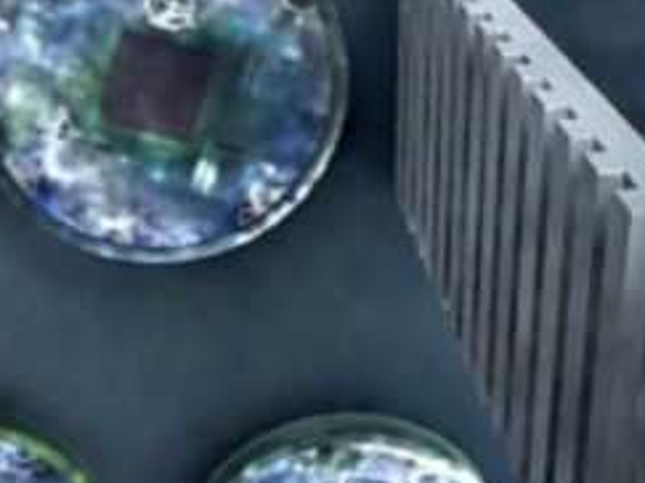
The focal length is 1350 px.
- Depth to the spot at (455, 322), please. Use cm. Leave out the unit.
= 8.8
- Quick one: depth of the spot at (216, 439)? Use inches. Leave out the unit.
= 4.7
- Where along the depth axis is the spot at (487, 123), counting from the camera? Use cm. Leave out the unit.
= 7.7
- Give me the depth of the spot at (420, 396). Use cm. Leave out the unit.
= 11.9
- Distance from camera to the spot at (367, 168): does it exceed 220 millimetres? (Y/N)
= N
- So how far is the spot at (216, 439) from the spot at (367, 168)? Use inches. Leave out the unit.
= 1.1
